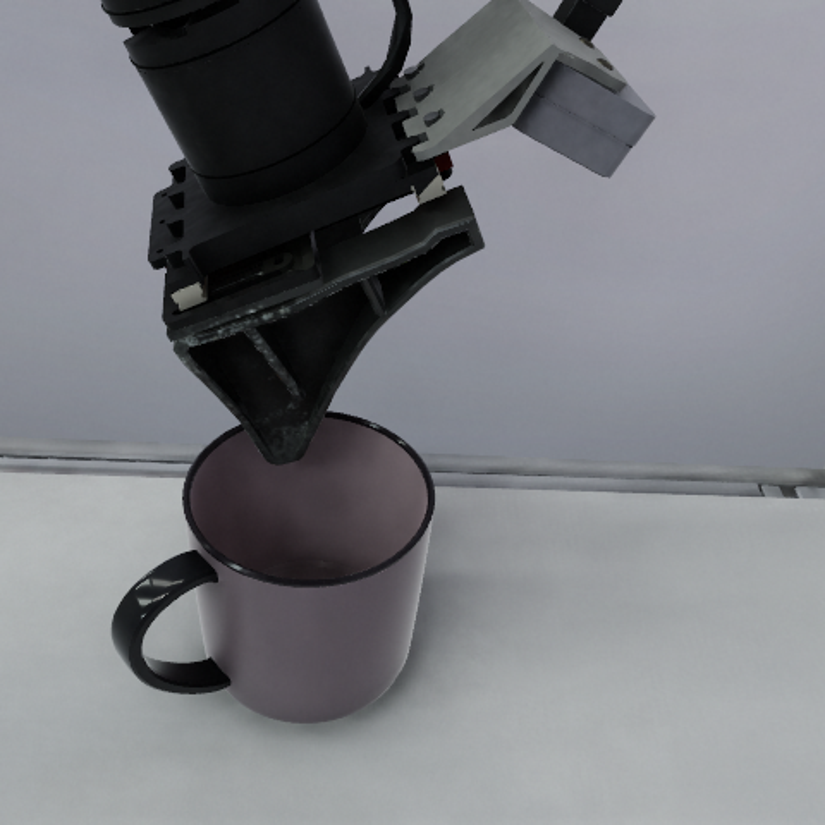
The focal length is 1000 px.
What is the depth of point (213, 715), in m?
0.386
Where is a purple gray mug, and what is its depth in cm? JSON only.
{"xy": [341, 549], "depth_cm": 43.6}
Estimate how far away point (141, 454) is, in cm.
54.7
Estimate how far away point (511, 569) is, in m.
0.455
